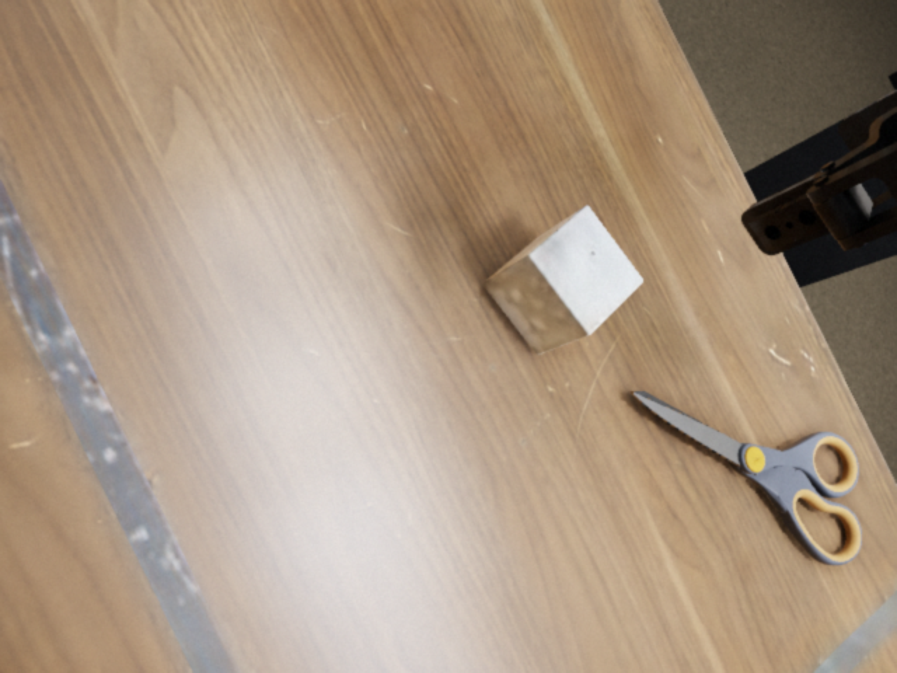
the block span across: 2.9 inches
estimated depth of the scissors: 19.1 inches
